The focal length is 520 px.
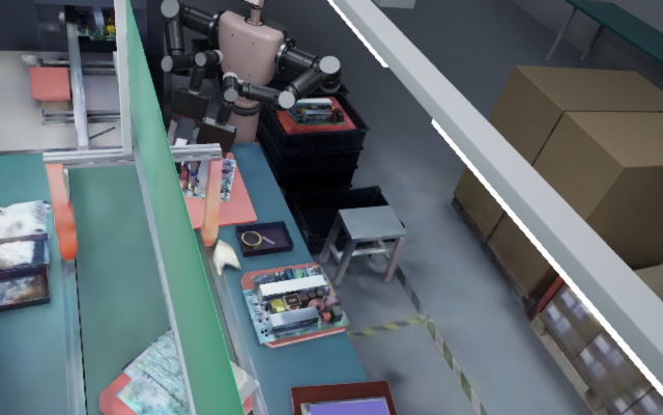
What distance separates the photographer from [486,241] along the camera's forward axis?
3.38m

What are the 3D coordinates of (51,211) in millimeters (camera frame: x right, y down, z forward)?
(-1083, 14, 2017)

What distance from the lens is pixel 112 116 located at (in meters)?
2.61

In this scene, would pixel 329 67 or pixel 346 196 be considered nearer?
pixel 329 67

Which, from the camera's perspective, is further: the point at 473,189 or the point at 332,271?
the point at 473,189

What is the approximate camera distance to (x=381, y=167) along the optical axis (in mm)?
3938

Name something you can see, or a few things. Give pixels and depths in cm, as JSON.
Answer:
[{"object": "orange rod", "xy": [63, 234], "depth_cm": 175.6}, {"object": "grey stool", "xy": [361, 220], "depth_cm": 281.7}, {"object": "large carton", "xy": [554, 91], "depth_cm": 288.0}]

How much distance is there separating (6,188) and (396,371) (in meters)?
1.95

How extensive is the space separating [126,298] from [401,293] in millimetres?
1679

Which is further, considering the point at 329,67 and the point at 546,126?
the point at 546,126

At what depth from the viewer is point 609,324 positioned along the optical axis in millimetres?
625

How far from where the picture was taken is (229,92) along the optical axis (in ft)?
6.60

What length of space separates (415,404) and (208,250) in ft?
4.24

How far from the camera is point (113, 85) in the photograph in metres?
2.87

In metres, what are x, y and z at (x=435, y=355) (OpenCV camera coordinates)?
(0.556, 0.788, 2.785)

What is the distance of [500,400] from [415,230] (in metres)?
1.21

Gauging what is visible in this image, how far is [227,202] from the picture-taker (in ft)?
7.43

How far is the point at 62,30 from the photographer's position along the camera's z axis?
3112mm
